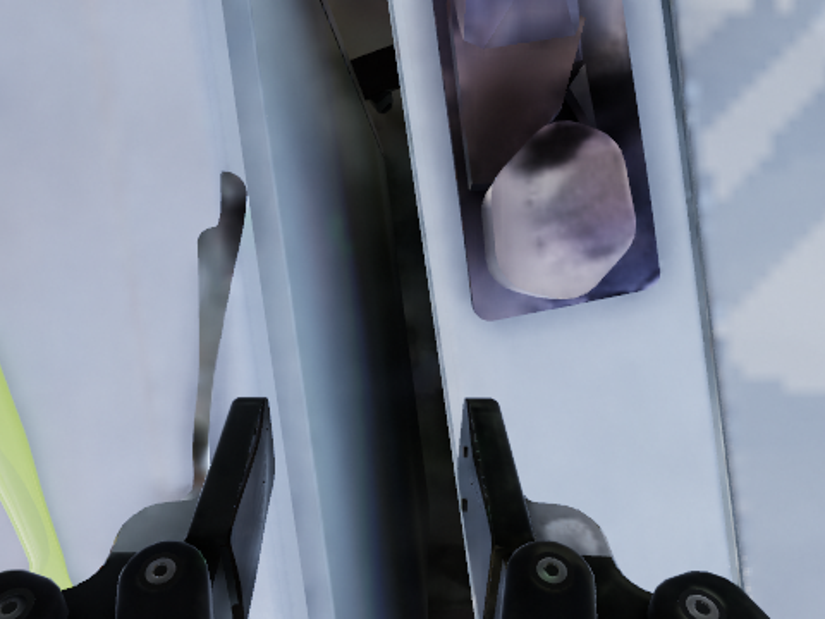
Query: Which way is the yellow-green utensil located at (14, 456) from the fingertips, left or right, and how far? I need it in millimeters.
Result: Left: 128 millimeters
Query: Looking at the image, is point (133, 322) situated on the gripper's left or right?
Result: Left
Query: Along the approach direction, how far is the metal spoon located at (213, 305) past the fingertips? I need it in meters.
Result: 0.087 meters
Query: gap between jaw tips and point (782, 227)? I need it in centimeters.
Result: 15.9 centimeters
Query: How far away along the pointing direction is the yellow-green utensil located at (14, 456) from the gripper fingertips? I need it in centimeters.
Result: 6.9 centimeters
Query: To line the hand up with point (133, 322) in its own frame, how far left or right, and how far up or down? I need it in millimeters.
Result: Left: 85 millimeters, down: 28 millimeters
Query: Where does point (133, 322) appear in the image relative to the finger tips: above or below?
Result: Above
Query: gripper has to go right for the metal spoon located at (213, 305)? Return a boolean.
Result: False
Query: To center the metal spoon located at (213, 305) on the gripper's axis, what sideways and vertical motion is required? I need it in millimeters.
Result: Left: 53 millimeters, down: 18 millimeters
